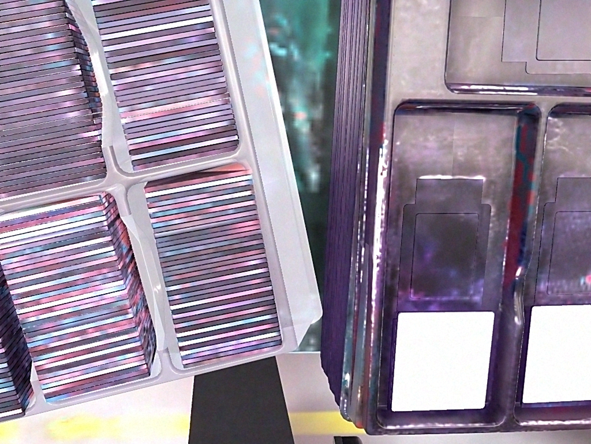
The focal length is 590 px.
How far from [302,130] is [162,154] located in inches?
3.26

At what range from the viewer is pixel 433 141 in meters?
0.25

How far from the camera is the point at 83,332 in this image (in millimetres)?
271

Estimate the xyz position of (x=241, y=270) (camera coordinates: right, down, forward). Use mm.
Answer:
(-25, 22, 276)

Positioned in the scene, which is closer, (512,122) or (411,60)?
(411,60)

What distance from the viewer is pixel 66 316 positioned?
0.27 m

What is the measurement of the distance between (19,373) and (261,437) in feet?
1.68

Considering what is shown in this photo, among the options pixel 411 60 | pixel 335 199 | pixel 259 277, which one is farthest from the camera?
pixel 335 199

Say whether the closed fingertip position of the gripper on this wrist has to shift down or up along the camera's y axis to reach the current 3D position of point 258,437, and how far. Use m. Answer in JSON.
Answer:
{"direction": "down", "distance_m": 0.204}

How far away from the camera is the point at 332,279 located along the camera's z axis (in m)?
0.31

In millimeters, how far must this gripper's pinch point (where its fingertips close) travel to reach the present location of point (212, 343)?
129

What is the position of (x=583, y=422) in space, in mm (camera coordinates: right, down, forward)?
(134, 93, 276)

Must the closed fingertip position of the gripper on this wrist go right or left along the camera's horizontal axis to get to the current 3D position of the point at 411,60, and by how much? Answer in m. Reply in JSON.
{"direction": "right", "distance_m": 0.061}

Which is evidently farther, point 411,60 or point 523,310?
point 523,310

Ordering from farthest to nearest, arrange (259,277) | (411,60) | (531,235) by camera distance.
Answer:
1. (259,277)
2. (531,235)
3. (411,60)

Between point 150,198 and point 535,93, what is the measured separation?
16.8 centimetres

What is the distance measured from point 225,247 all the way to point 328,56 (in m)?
0.11

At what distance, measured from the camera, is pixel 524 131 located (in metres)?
0.25

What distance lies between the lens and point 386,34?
229mm

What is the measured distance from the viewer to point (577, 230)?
0.883 ft

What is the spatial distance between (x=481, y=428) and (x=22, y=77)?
9.92 inches

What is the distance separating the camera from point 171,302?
27.5 cm

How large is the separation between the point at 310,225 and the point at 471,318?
10.0cm

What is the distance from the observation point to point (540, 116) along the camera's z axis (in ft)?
0.80

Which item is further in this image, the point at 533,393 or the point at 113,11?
the point at 533,393

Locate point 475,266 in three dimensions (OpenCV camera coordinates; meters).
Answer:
(0.081, 0.020, 0.266)

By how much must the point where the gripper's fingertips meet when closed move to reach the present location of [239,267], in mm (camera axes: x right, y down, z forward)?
(-10, -44, 121)
